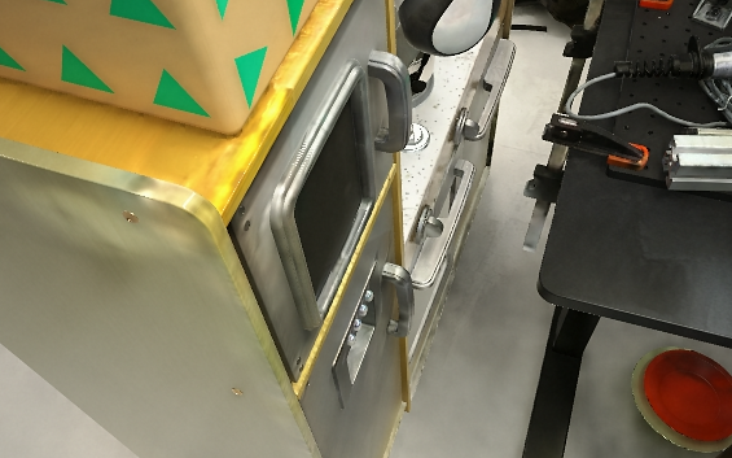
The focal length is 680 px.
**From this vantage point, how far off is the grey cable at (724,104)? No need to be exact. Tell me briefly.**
About 74 cm.

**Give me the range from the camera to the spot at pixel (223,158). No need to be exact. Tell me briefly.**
Close to 37 cm.

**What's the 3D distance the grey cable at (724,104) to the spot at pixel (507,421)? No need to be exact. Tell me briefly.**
approx 75 cm

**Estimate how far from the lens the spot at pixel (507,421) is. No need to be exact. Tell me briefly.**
The depth is 129 cm.

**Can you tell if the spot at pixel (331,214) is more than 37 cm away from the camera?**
Yes.

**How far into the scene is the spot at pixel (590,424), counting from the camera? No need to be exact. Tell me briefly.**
Its depth is about 128 cm.

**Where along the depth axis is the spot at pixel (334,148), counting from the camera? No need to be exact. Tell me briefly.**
Roughly 50 cm from the viewpoint.

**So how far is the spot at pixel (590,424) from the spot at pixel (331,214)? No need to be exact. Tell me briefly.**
95 cm or so.

